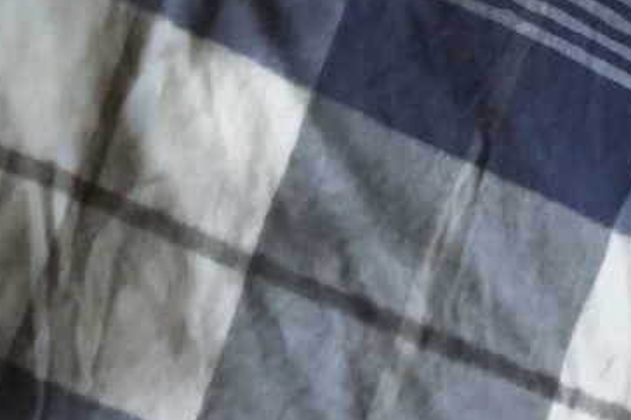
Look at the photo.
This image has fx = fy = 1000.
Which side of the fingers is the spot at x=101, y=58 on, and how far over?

Probably 80 millimeters to the left.

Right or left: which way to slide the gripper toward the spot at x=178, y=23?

The spot at x=178, y=23? left.

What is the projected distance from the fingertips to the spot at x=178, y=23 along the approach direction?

Still 310 millimeters.

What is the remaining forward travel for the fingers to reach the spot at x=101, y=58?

304 millimeters along the approach axis.

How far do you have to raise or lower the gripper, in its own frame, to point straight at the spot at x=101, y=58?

It's 21 millimeters up.

